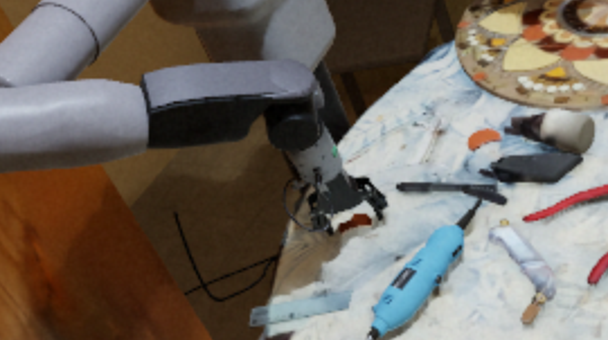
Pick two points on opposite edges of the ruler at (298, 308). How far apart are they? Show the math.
True span ≈ 13.7 cm
Edge pixels: (250, 318), (351, 299)
Span in the image = √((351 − 250)² + (318 − 299)²) = 103 px
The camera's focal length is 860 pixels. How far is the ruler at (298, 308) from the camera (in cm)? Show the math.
Distance = focal length × true span / span in the image = 860 × 13.7 / 103 = 114.4 cm
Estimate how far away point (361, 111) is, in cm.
275.6
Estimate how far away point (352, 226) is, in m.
1.192
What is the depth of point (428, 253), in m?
1.048
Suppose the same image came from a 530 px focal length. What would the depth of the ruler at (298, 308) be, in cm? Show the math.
Distance = focal length × true span / span in the image = 530 × 13.7 / 103 = 70.5 cm
